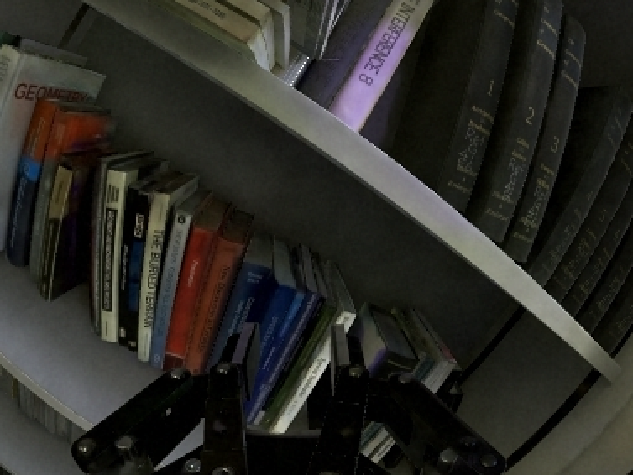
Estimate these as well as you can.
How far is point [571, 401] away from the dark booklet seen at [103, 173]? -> about 70.3 cm
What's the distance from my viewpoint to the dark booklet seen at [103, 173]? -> about 33.1 cm
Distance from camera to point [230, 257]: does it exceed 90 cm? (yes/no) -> no
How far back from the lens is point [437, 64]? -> about 36.2 cm
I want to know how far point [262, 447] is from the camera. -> about 8.9 cm
